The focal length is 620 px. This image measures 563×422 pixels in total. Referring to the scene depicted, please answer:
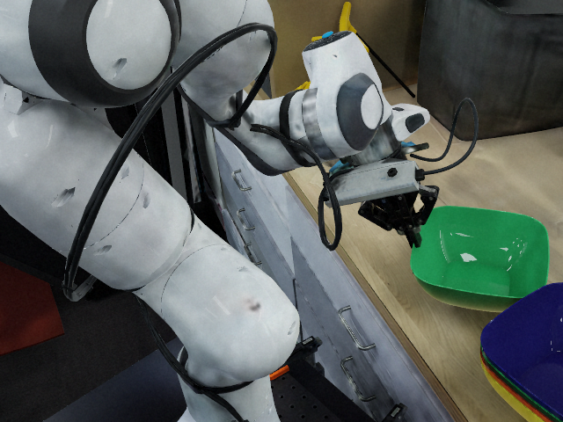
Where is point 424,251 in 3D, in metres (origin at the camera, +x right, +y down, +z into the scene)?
(0.231, 0.066, 0.995)

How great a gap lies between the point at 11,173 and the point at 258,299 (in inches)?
10.07

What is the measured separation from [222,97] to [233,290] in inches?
7.83

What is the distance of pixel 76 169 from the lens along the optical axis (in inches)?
18.24

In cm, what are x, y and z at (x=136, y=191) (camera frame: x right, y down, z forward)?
(-12.0, -1.6, 51.0)

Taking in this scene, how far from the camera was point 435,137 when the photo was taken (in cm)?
138.1

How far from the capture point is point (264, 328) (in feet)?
1.922

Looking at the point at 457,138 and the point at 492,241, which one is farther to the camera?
the point at 457,138

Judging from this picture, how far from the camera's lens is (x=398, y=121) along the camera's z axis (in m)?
0.847

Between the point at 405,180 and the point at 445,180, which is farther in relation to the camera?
the point at 445,180

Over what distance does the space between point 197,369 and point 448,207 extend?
54.7 centimetres

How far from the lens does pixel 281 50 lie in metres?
1.412

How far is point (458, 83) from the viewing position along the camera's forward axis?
4.298 feet

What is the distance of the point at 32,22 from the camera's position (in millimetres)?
389

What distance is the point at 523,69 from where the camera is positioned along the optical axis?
120.1 cm

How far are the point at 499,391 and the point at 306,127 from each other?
0.407 m

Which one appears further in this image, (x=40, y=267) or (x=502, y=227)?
(x=40, y=267)

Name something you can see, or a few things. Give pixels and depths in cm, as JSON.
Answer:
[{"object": "hex key", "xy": [344, 18], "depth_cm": 135.8}, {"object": "yellow bowl", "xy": [512, 399], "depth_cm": 74.3}, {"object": "drawer", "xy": [341, 339], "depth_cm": 128.2}, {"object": "green bowl", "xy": [552, 416], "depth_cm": 69.4}]
